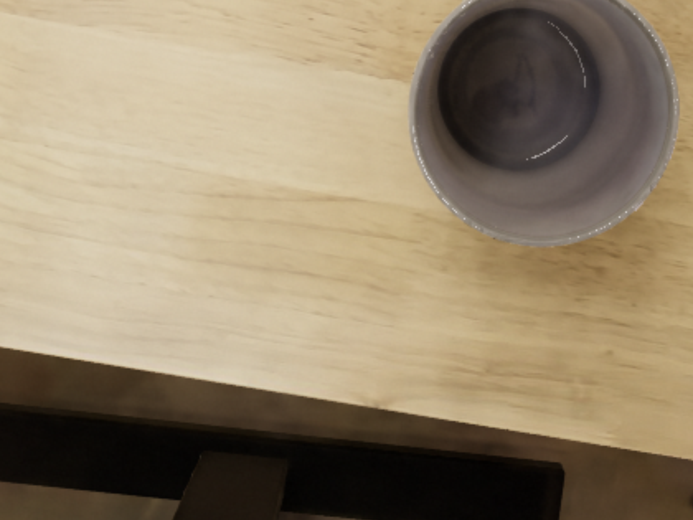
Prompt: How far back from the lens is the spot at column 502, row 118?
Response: 51.1cm.

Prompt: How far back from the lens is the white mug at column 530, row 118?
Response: 51.0cm.

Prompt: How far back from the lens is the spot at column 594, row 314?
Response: 53.4cm.

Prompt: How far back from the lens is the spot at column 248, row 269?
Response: 54.0cm.

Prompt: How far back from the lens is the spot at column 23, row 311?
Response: 55.0cm.

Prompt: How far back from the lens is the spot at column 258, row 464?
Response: 117.7cm.

